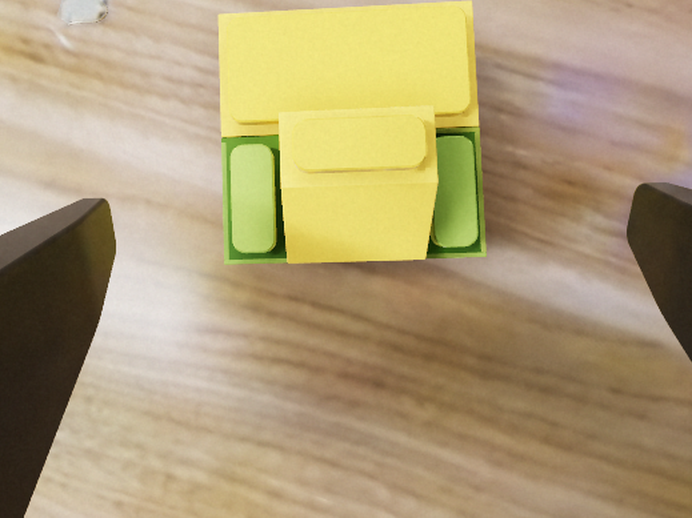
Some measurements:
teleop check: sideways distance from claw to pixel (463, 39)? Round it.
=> Right 1 inch
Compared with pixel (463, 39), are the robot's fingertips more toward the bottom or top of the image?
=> Bottom
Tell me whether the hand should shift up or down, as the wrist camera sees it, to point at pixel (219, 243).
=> Down
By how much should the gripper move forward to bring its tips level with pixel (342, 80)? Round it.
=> 2 inches
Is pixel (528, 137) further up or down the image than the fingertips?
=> Up
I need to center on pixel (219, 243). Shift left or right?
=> Left
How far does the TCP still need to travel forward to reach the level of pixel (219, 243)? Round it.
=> 3 inches
